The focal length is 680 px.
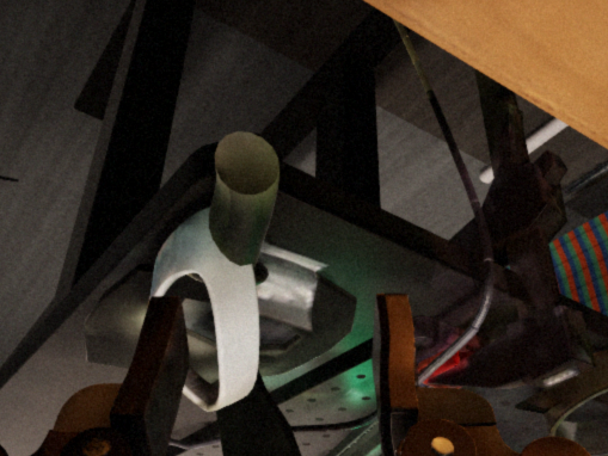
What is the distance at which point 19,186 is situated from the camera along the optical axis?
5.452 feet

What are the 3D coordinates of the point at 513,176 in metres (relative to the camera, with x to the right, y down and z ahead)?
(0.121, -0.030, 0.394)

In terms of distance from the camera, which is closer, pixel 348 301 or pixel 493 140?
pixel 348 301

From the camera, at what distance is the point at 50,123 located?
1477mm

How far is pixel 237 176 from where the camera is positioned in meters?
0.254

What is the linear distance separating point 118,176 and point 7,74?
74.6 cm

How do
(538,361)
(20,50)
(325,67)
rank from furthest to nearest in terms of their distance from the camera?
(20,50)
(325,67)
(538,361)

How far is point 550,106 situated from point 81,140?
4.674 feet

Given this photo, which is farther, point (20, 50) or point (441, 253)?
point (20, 50)

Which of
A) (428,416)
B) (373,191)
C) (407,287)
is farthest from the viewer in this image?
(373,191)

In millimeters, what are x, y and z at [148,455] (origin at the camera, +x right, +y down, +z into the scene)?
(-30, 43, 130)

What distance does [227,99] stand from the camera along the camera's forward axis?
140.5cm

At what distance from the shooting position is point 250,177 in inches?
10.00

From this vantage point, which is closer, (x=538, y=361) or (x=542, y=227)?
(x=538, y=361)

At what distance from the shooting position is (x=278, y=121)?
4.311 feet

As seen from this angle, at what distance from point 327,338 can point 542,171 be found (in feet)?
0.508

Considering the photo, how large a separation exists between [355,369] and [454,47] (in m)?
0.246

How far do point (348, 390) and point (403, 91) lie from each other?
1025mm

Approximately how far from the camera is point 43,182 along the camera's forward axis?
1.644m

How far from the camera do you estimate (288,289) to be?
1.109 feet

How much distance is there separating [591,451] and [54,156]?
1.396m

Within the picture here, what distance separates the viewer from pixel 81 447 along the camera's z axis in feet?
0.385

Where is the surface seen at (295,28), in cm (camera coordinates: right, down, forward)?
(-1.5, -36.8, 125.2)
